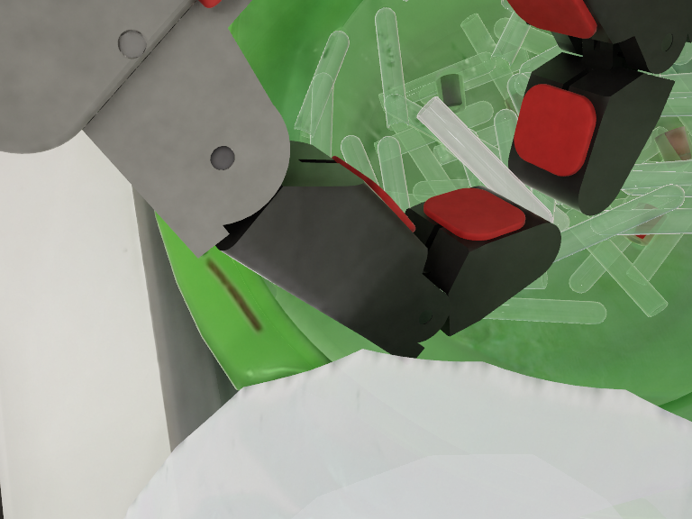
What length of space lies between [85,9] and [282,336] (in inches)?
5.48

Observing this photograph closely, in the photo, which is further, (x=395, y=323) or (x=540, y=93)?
(x=540, y=93)

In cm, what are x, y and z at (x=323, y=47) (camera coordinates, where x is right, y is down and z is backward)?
(-1.2, -11.4, -32.2)

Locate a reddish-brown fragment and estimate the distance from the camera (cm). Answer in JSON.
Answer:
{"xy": [681, 141], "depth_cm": 28.6}

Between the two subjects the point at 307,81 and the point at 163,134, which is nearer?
the point at 163,134

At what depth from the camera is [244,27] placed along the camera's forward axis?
26.2cm

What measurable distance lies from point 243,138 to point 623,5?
0.128 metres

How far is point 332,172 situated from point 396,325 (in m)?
0.058

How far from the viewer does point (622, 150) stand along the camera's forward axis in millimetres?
218

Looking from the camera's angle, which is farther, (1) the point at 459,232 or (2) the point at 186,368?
(2) the point at 186,368

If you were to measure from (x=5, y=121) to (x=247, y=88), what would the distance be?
4.8 centimetres

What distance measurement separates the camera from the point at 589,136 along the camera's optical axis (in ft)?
0.681

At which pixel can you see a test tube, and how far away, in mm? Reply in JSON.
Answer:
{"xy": [441, 123], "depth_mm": 235}

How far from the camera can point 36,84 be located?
0.370ft

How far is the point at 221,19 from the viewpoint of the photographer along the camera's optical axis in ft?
0.411

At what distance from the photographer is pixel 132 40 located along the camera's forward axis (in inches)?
4.61

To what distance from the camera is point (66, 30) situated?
11.1cm

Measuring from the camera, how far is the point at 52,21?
10.9 cm

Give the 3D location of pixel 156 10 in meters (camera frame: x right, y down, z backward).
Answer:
(-0.037, -0.048, -0.117)
